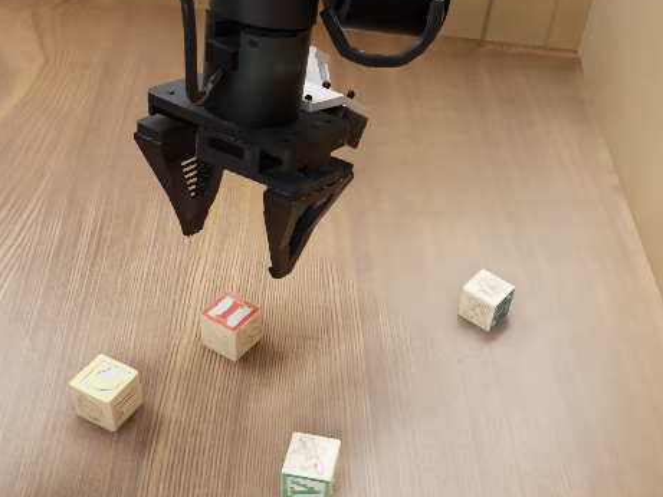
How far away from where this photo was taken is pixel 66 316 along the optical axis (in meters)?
0.62

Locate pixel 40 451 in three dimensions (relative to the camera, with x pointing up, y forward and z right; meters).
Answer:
(-0.125, 0.536, -0.174)

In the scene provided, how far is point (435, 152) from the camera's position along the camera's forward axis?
80.4cm

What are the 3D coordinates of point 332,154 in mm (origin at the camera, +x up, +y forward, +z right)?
(86, 790, 4)

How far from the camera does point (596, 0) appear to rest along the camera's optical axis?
93.2cm

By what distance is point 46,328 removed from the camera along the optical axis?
612 millimetres

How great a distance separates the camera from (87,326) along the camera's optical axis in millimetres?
615

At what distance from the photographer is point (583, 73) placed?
3.095ft

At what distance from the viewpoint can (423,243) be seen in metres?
0.70

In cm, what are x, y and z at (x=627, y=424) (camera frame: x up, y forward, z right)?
(-12.6, 56.8, 21.1)

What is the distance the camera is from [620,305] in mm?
660

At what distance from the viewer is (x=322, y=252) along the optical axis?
0.69 metres
